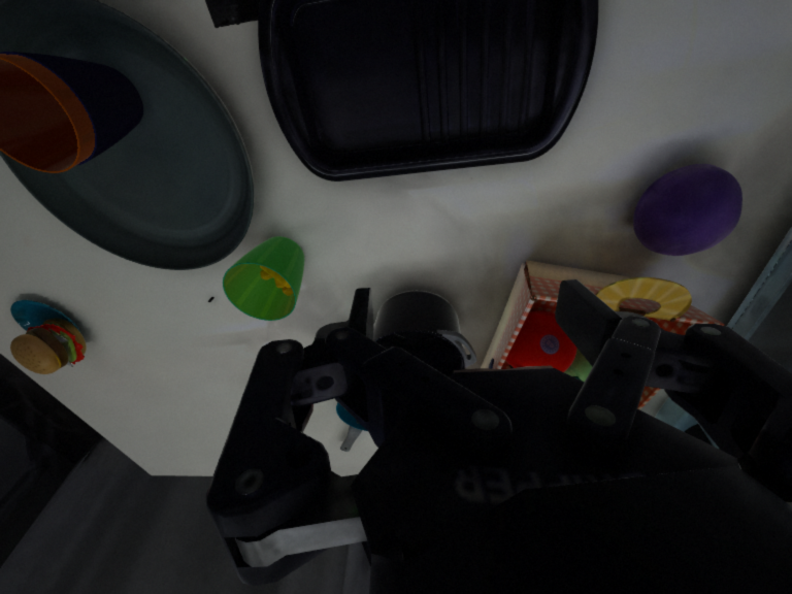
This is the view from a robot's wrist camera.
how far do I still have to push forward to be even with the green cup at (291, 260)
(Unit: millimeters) 203 mm
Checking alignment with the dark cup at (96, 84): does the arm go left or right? Left
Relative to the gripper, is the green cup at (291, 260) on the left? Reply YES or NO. YES
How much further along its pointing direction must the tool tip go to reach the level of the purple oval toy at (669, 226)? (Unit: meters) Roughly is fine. 0.15 m
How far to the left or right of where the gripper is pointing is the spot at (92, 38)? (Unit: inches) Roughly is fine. Left 11 in
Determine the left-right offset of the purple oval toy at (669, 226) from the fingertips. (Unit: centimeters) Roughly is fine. Right 21 cm
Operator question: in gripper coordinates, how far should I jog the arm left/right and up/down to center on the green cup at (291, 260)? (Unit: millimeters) Left 143 mm / down 62 mm
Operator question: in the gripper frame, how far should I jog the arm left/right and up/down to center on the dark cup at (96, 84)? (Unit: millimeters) Left 265 mm / up 100 mm
